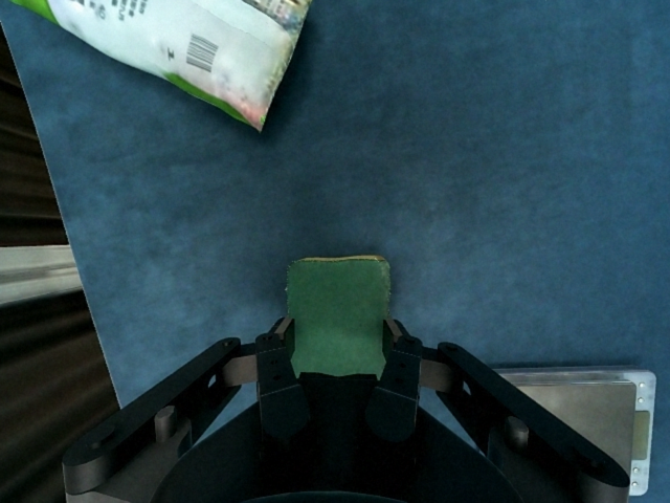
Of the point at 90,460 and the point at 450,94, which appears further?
the point at 450,94

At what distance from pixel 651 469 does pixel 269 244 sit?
1.199 ft

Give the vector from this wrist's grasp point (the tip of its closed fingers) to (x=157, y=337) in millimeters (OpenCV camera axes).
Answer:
(-155, 19, 22)

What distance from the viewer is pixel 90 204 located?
0.528 ft

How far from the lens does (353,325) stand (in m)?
0.131

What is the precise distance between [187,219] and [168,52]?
0.347 ft

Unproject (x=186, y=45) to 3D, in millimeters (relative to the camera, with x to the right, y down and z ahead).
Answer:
(-91, -126, 121)

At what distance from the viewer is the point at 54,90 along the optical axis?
15.5 centimetres

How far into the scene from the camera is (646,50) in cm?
13.8

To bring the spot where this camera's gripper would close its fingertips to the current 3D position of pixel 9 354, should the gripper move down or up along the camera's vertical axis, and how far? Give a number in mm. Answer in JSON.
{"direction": "down", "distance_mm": 42}

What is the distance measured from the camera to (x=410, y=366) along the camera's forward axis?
0.075 metres

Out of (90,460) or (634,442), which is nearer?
(90,460)

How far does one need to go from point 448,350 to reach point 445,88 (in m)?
0.177

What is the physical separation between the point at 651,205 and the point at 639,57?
10.6 cm

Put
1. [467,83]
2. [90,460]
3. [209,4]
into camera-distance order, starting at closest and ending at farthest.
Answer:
[90,460] < [209,4] < [467,83]

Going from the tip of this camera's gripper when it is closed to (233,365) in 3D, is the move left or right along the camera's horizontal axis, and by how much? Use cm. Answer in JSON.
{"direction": "left", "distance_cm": 5.1}

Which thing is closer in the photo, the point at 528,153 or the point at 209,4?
the point at 209,4

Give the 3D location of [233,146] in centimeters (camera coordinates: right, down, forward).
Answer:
(-7.9, -8.2, 15.3)

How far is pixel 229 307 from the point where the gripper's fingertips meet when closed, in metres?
0.093

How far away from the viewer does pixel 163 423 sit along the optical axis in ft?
0.191

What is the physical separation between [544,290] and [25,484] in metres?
0.476

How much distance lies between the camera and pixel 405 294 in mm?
158

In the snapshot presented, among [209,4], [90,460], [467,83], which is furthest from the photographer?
[467,83]

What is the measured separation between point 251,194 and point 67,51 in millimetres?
178

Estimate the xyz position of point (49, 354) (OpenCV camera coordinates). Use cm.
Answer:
(-30.1, 10.9, 20.8)

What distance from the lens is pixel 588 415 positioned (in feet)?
0.469

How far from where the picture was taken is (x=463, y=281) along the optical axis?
0.156 metres
